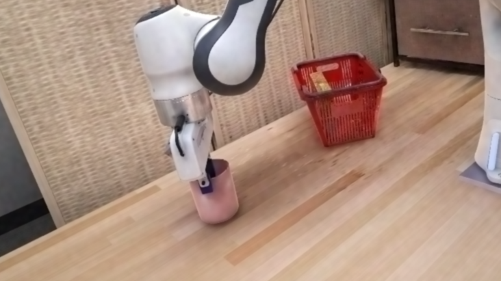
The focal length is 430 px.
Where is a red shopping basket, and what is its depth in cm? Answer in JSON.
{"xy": [358, 67], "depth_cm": 117.8}
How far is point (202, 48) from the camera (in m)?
0.582
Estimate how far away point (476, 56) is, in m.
1.248
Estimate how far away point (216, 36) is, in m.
0.579
